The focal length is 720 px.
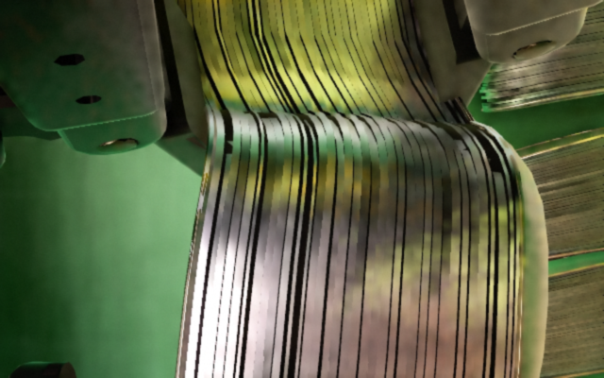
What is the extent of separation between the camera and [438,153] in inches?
3.93

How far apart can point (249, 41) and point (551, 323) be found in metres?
0.168

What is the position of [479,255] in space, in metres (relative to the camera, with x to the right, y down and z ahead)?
(0.023, 0.008, 0.092)

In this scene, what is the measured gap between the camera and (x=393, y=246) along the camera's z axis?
3.63 inches

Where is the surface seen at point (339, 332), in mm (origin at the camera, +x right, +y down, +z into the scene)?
(5, 18, 90)

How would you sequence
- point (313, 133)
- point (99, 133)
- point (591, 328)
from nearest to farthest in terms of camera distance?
point (99, 133), point (313, 133), point (591, 328)

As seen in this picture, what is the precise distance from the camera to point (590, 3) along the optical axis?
0.201 feet

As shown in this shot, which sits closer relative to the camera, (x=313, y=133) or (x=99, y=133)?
(x=99, y=133)

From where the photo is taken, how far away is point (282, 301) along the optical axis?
0.091m

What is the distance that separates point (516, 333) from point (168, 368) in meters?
0.191

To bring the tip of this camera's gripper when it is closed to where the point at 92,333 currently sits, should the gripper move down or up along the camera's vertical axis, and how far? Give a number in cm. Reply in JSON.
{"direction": "down", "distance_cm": 2.8}

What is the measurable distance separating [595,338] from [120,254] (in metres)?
0.164

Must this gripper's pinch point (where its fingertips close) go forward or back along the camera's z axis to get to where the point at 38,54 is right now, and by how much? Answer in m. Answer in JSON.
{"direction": "back", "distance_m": 0.054}

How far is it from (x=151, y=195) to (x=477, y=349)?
177 millimetres

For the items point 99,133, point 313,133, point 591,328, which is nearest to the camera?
point 99,133

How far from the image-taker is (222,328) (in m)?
0.091

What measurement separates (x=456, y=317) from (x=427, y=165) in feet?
0.067

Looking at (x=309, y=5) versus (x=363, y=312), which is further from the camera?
(x=309, y=5)

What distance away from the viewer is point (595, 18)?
0.225m

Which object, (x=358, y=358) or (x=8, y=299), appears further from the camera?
(x=8, y=299)

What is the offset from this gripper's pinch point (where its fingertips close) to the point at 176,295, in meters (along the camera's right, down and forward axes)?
(-0.051, 0.014, 0.154)

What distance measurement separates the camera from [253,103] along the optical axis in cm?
11.3

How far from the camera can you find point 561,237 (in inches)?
9.27

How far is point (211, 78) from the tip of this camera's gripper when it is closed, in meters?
0.048

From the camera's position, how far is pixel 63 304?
256 mm

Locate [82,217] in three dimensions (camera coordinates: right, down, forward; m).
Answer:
(-0.076, 0.010, 0.251)
